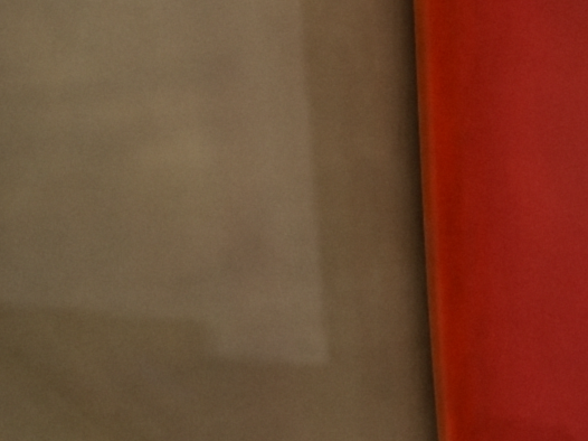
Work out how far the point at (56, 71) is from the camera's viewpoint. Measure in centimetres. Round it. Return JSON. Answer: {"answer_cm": 20}
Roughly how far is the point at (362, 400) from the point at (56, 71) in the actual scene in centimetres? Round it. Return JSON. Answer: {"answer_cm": 6}
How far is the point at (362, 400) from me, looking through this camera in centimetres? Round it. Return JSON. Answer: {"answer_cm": 21}
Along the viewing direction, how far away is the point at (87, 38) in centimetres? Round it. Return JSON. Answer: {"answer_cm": 20}
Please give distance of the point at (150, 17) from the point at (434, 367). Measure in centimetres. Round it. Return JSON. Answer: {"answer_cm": 6}
